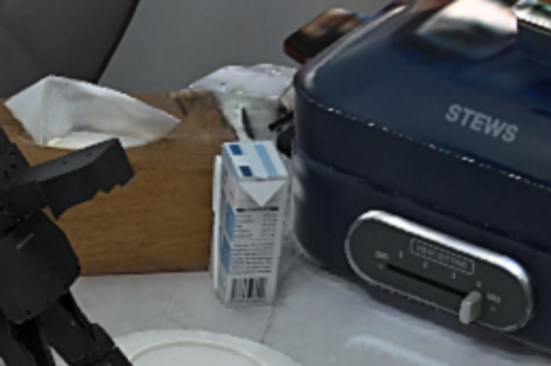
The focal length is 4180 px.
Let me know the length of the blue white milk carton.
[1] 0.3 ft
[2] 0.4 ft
2
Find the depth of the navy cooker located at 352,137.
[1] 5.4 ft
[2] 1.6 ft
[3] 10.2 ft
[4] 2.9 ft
3
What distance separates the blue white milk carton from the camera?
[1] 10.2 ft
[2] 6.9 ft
1
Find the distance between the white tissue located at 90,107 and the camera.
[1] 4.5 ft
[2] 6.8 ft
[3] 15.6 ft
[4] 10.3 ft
4
